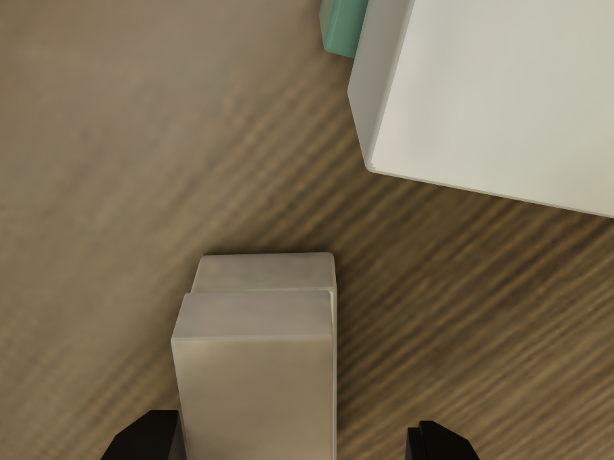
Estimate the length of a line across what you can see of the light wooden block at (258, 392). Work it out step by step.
Physical span ≈ 2.9 cm
Edge pixels: (178, 392), (333, 392)
Span in pixels = 333 − 178 = 155 px
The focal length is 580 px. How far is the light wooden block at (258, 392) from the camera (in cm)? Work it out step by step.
Distance from the camera = focal length × physical span ÷ span in pixels = 580 × 2.9 ÷ 155 = 10.9 cm
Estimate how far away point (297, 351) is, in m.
0.105
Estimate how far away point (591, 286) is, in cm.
13.7
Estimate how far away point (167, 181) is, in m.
0.120
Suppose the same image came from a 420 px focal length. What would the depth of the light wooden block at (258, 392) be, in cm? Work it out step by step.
Distance from the camera = focal length × physical span ÷ span in pixels = 420 × 2.9 ÷ 155 = 7.9 cm
